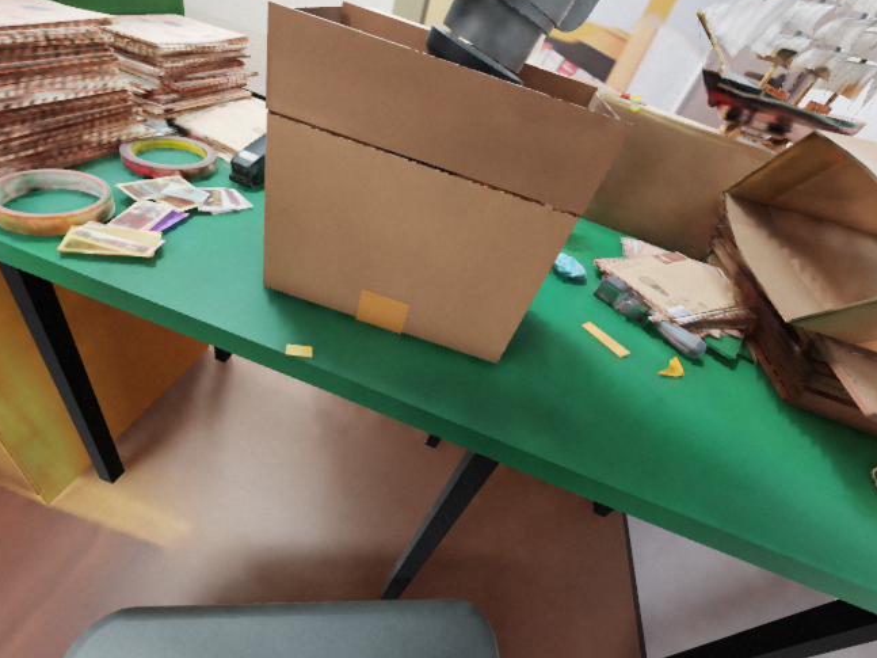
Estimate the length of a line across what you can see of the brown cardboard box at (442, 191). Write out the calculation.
Physical size: about 22.1 cm
Endpoints: (265, 131), (569, 234)
Size in pixels = sqrt((569 - 265)^2 + (234 - 131)^2) = 321 px
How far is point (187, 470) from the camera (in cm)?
89.4
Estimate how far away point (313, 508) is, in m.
0.90
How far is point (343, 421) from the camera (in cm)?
108.2
